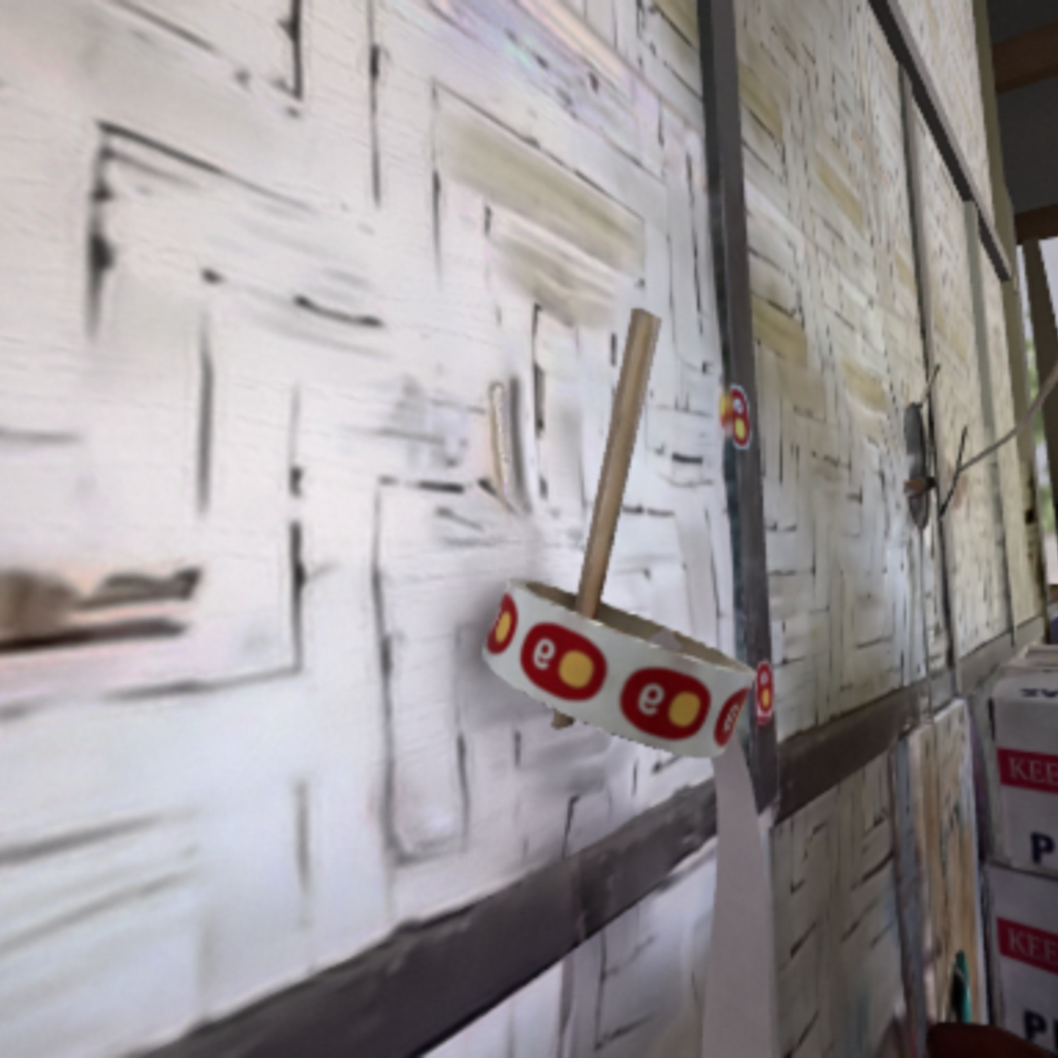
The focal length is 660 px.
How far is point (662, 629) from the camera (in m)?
0.300
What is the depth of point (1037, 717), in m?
0.871
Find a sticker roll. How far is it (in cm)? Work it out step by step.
Position in the image: (640, 690)
Endpoints: (493, 621), (738, 719)
Size in the image = √((738 − 493)² + (719 − 621)²) = 264 px
Real size ≈ 9.4 cm
Depth = focal length × real size / size in the image = 660 × 9.4 / 264 = 23.5 cm
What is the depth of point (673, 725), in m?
0.217
